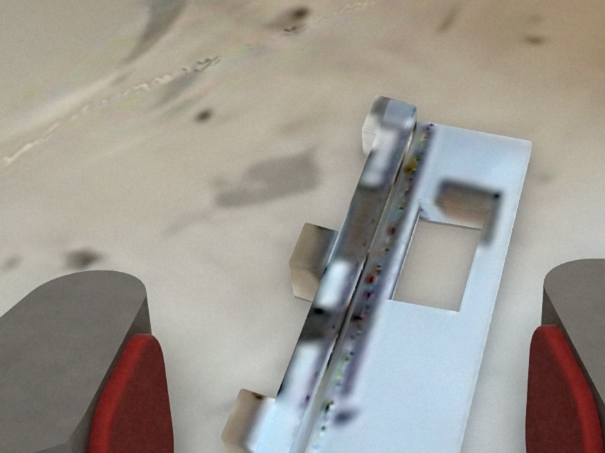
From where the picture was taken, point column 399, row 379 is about 0.18 metres away.
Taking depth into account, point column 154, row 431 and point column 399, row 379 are 0.05 metres apart.
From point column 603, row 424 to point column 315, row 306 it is 0.07 metres.
